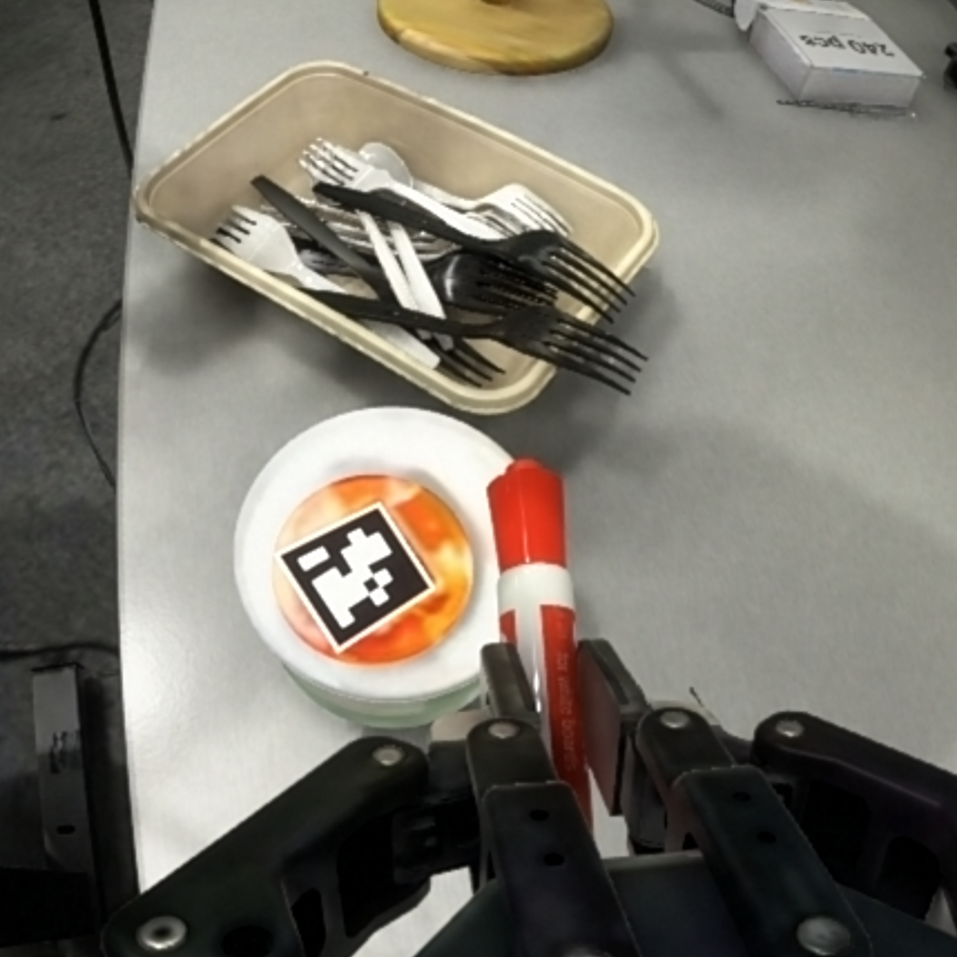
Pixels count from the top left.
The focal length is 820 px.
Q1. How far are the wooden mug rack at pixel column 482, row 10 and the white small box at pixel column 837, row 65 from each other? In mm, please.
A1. 249

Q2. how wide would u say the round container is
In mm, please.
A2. 63

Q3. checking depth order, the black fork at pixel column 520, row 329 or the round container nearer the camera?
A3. round container

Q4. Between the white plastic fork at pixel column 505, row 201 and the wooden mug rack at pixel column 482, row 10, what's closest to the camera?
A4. white plastic fork

